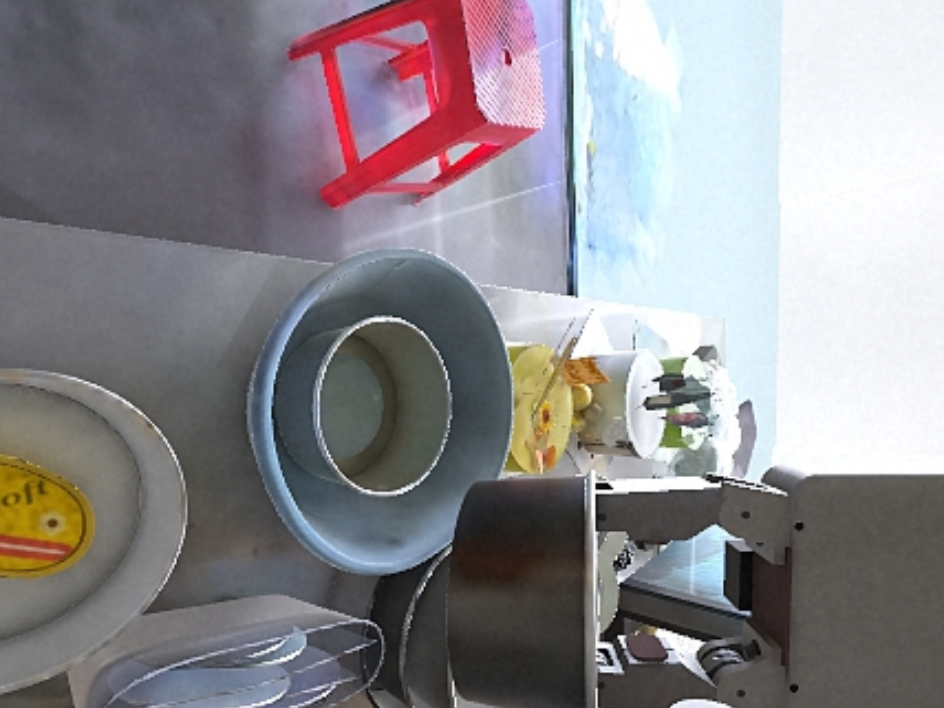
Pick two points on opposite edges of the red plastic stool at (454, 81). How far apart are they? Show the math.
Physical size ≈ 48.3 cm
Edge pixels: (337, 129), (538, 48)
Size in the image = sqrt((538 - 337)^2 + (129 - 48)^2) = 217 px
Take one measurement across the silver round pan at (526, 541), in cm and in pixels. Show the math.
Physical size ≈ 7.9 cm
Edge pixels: (446, 603), (597, 603)
Size in the image = 597 - 446 = 151 px
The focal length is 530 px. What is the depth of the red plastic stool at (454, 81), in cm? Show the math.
Depth = focal length * physical size / size in the image = 530 * 48.3 / 217 = 118.0 cm
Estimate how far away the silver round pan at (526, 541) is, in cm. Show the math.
Depth = focal length * physical size / size in the image = 530 * 7.9 / 151 = 27.7 cm
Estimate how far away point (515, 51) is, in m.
1.119
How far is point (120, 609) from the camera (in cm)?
37.4
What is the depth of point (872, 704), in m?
0.301
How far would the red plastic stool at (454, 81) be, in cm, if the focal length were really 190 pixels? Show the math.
Depth = focal length * physical size / size in the image = 190 * 48.3 / 217 = 42.3 cm
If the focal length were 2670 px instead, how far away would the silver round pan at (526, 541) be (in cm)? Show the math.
Depth = focal length * physical size / size in the image = 2670 * 7.9 / 151 = 139.7 cm
